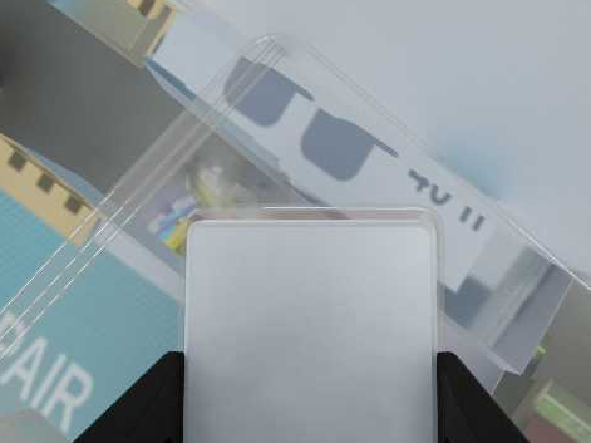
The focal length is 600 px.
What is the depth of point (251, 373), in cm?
10.7
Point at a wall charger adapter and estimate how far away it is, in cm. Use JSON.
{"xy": [335, 301], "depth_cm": 10.8}
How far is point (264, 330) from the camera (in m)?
0.108
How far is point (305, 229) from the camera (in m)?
0.110
